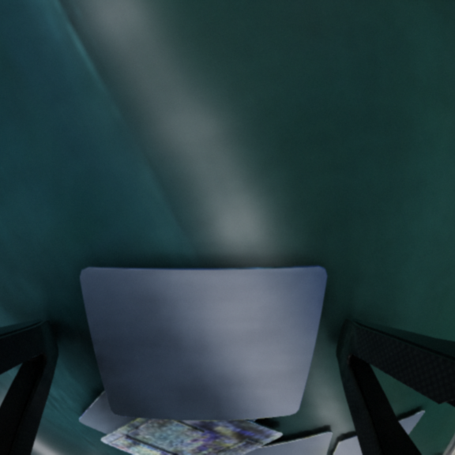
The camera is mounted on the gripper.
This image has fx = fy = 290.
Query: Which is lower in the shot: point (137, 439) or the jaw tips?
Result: point (137, 439)
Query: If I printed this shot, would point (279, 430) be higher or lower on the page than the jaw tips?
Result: lower
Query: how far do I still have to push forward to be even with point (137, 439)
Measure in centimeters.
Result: 0.7cm
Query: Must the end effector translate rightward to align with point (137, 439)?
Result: nope
